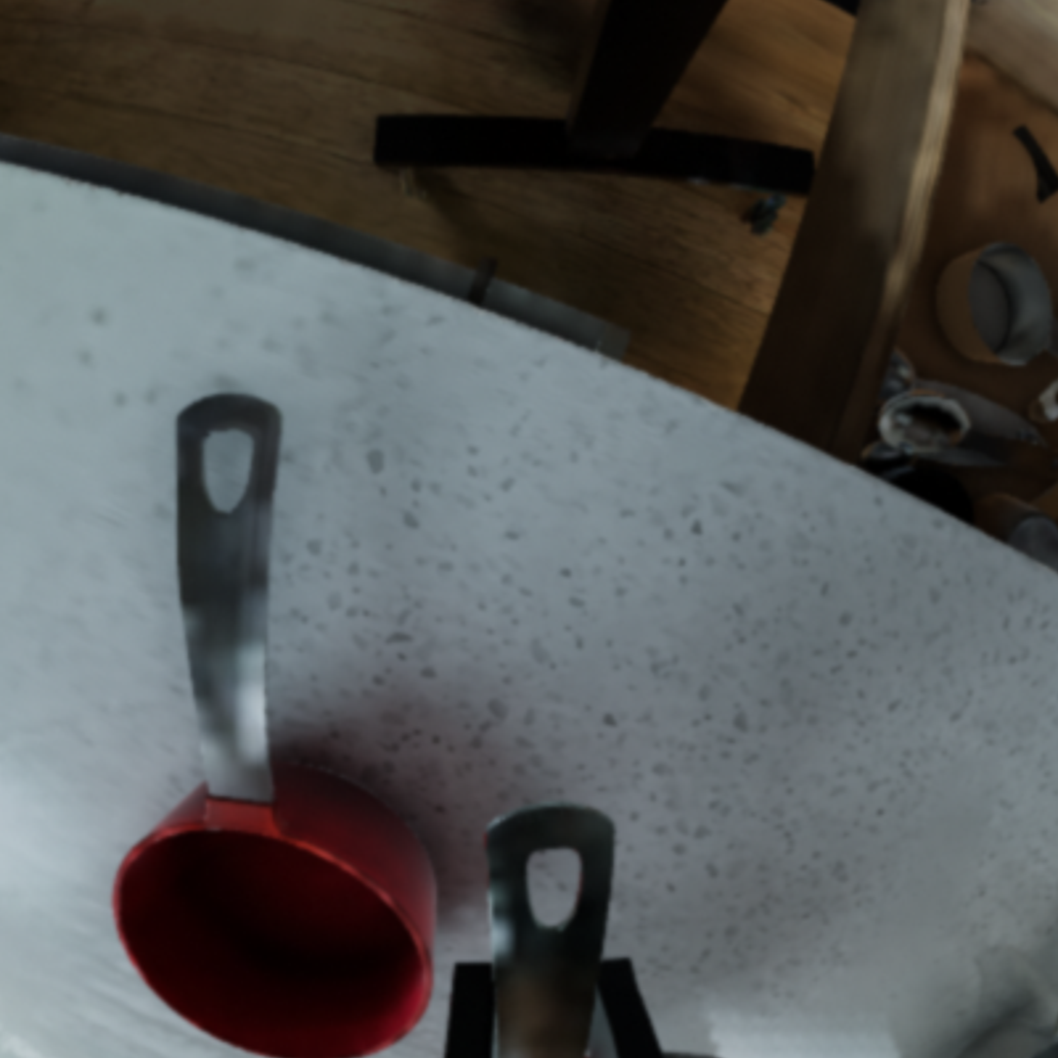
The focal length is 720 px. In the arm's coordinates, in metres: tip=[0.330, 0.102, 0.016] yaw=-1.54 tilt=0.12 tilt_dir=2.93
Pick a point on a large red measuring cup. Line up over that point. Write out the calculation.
Large red measuring cup: at (334, 948)
Going straight down, the gripper lands at: (532, 850)
Gap right in the image ~ -0.051 m
Gap up in the image ~ -0.033 m
Image right, in the arm's axes = (cos(yaw), sin(yaw)) = (cos(-1.54), sin(-1.54)) = (0.031, -1.000)
Image up, in the arm's axes = (-sin(yaw), cos(yaw)) = (1.000, 0.031)
Move = gap right * image right + gap up * image up = -0.051 * (0.031, -1.000) + (-0.033) * (1.000, 0.031) = (-0.035, 0.050) m
Target = tip + move = (0.330, 0.102) + (-0.035, 0.050) = (0.295, 0.152) m
Distance to move = sqrt((-0.035)**2 + 0.050**2) = 0.061 m
Lined up to begin with (within 0.02 m)? 0.061 >= 0.02, so no
